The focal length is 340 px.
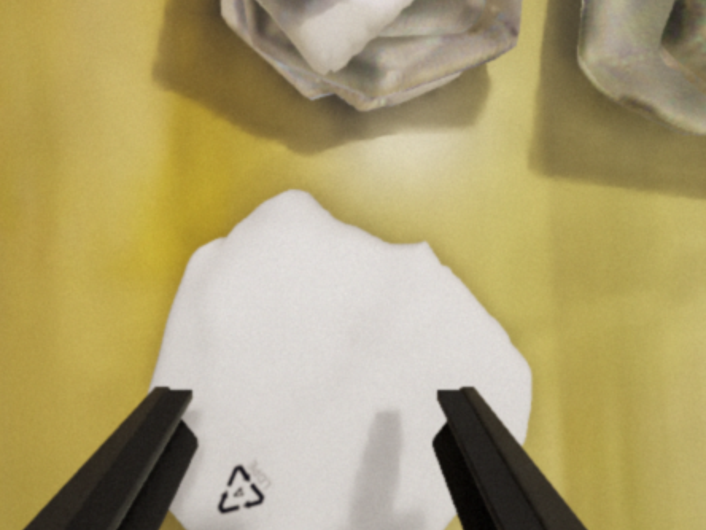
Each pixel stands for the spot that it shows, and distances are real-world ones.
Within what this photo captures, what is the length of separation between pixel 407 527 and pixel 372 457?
40mm

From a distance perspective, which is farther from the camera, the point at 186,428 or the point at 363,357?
the point at 363,357

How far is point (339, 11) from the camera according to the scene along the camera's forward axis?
126mm

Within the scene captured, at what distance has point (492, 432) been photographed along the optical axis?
0.094 meters

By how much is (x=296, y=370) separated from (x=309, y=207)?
82 millimetres

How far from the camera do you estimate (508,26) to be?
0.157 metres

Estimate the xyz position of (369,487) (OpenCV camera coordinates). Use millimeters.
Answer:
(6, 105, 165)

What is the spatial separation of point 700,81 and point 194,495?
29.4 centimetres

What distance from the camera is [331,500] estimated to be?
16.2cm

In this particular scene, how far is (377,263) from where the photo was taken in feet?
0.571

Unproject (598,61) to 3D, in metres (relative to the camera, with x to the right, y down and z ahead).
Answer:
(0.116, -0.098, 0.167)

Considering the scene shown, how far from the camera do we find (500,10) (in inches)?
6.17

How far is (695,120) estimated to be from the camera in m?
0.171

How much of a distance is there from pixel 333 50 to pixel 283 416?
164 millimetres

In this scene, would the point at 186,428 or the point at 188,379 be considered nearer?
the point at 186,428

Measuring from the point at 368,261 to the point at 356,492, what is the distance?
10.9 cm

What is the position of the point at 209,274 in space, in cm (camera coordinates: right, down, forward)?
(-7.2, 0.5, 15.9)

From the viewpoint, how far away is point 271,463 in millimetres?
159

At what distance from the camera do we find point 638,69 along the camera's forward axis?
16.6 cm

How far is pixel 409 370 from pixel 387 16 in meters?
0.152

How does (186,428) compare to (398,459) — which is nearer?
(186,428)
